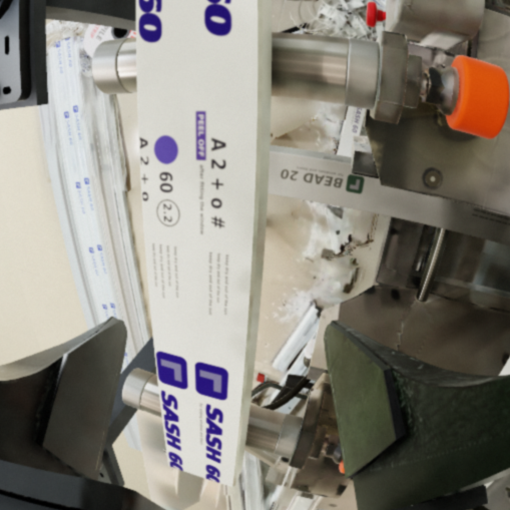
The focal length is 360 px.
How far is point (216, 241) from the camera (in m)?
0.161
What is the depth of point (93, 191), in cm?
136.8
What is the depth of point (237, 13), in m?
0.116
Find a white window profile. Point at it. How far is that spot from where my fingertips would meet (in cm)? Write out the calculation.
Where the fingertips would meet: at (223, 318), depth ~ 14.3 cm
White window profile: at (212, 109), depth ~ 13.7 cm
Ahead = object depth - fingertip depth = 13.7 - 14.3 = -0.6 cm
Right of the fingertips ~ -0.4 cm
Down from the fingertips ~ -8.5 cm
Straight-line distance = sqrt(ahead**2 + right**2 + down**2) = sqrt((-0.6)**2 + (-0.4)**2 + (-8.5)**2) = 8.5 cm
